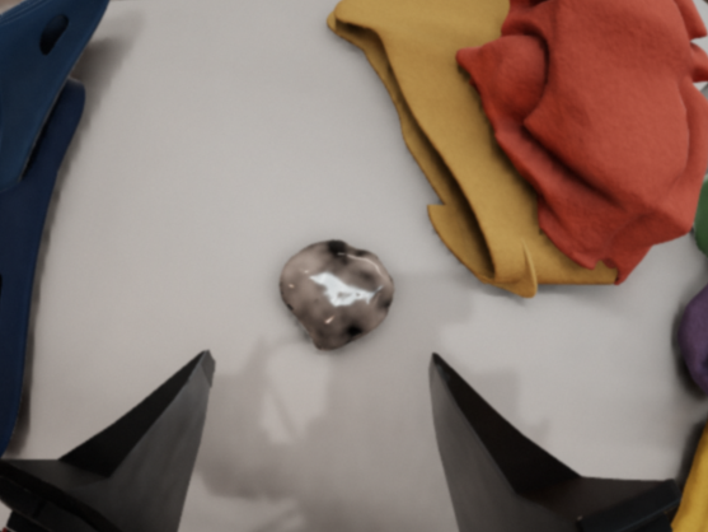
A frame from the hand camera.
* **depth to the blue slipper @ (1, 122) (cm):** 11
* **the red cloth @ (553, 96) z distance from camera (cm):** 12
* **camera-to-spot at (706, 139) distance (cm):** 10
